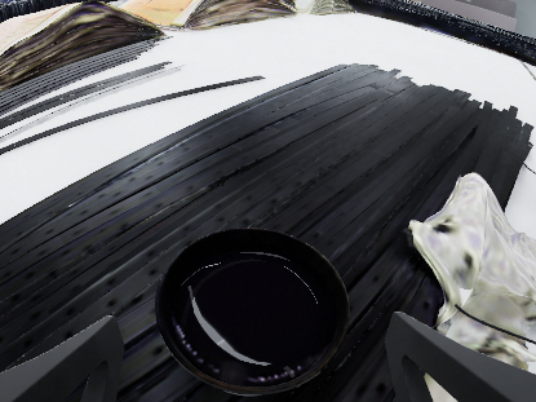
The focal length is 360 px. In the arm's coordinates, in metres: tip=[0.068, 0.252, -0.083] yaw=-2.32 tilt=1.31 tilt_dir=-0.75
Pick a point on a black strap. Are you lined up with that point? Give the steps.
Black strap: at (51, 132)
Going straight down, the gripper lands at: (254, 340)
Offset right in the image: about -0.208 m
Offset up in the image: about 0.242 m
Image right, in the arm's axes = (cos(yaw), sin(yaw)) = (cos(-2.32), sin(-2.32)) = (-0.681, -0.732)
Image up, in the arm's axes = (-sin(yaw), cos(yaw)) = (0.732, -0.681)
Move = offset right * image right + offset up * image up = -0.208 * (-0.681, -0.732) + 0.242 * (0.732, -0.681) = (0.319, -0.013) m
Goal = tip + move = (0.068, 0.252) + (0.319, -0.013) = (0.387, 0.239) m
Length of the move = sqrt(0.319^2 + (-0.013)^2) = 0.319 m
Lined up (within 0.02 m)? 0.319 >= 0.02, so no
